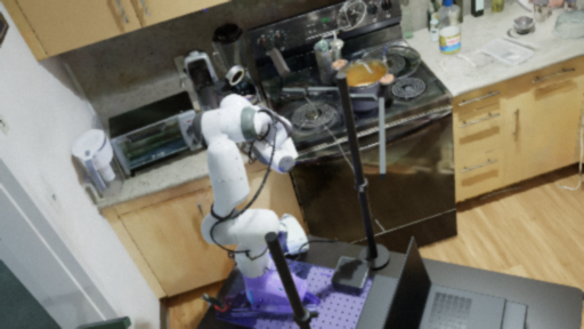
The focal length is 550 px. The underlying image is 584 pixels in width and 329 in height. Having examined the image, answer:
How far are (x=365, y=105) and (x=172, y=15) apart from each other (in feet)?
2.956

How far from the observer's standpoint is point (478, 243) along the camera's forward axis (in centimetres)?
288.6

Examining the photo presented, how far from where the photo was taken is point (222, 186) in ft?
5.400

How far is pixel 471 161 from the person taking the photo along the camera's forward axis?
9.210 ft

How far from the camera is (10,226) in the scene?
6.127 ft

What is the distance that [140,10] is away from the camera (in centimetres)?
225.6

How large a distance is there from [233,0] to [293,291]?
5.584 ft

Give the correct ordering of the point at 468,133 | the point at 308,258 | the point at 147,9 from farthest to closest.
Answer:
1. the point at 468,133
2. the point at 147,9
3. the point at 308,258

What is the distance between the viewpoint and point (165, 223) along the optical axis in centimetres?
261.1

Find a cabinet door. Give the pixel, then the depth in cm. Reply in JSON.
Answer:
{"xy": [544, 121], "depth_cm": 275.4}

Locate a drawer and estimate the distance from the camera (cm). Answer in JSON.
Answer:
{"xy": [468, 136], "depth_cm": 269.7}

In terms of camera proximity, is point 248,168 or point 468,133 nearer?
point 248,168

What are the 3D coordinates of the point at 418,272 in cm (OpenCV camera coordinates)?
(38.2, 32.7, 167.0)

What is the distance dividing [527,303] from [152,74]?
1.973 metres

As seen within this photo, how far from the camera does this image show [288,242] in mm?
2058

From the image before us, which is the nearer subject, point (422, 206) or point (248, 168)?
point (248, 168)

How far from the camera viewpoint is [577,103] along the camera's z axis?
8.952 ft

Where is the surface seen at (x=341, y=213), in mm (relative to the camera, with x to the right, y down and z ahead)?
(238, 232, 2641)

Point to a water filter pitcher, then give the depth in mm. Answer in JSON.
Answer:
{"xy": [112, 185], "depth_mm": 2406}

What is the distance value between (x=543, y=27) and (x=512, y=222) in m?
1.006
